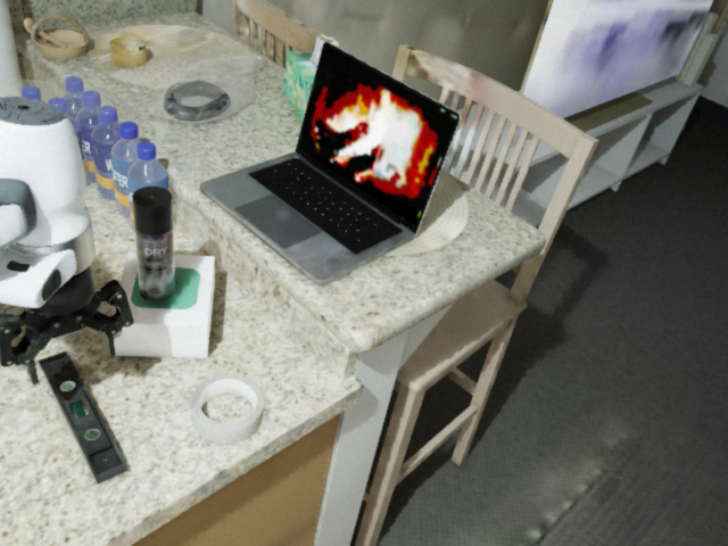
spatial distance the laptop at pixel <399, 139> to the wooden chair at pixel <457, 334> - 0.48 metres
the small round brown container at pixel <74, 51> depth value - 1.44 metres
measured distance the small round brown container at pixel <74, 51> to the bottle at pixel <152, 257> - 0.76 metres
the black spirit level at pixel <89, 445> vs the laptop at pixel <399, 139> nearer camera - the black spirit level
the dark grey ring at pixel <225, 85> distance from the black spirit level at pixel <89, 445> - 0.82 metres
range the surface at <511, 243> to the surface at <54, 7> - 1.19 metres
